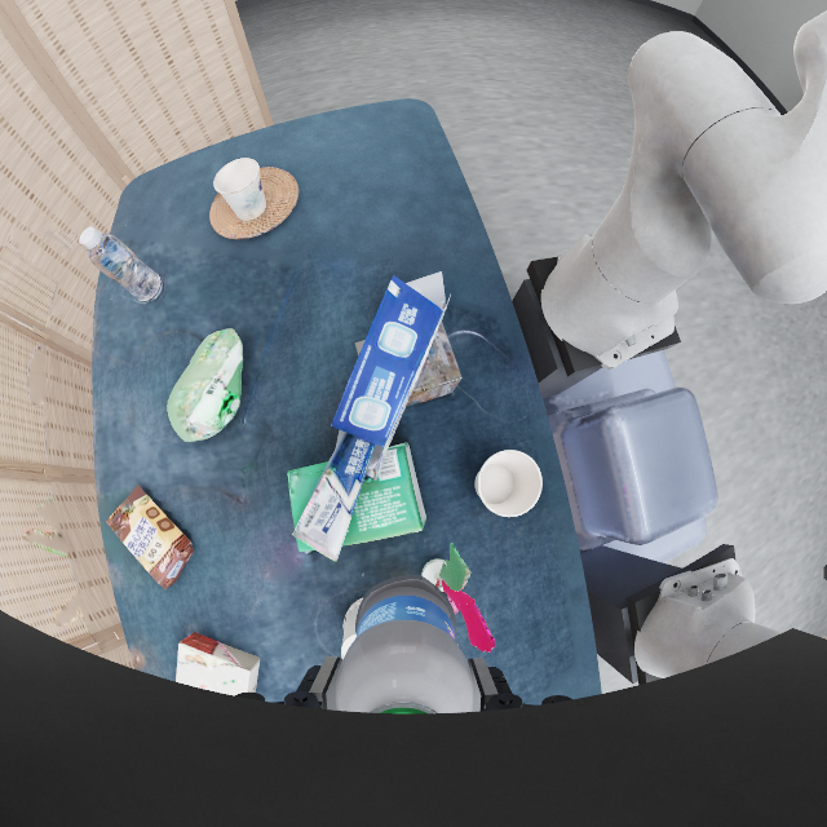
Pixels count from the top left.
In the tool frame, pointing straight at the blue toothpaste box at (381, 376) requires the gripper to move up.
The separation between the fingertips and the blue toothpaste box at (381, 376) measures 304 millimetres.
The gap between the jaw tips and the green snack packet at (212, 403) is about 421 millimetres.
